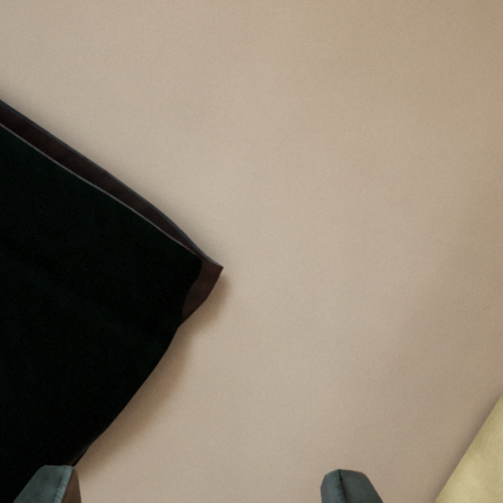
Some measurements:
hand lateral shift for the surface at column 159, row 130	1.0 centimetres to the left
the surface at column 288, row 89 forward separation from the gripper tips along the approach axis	7.7 centimetres
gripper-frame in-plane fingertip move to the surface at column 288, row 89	1.6 centimetres to the right, then 2.8 centimetres up
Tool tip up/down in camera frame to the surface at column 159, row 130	up
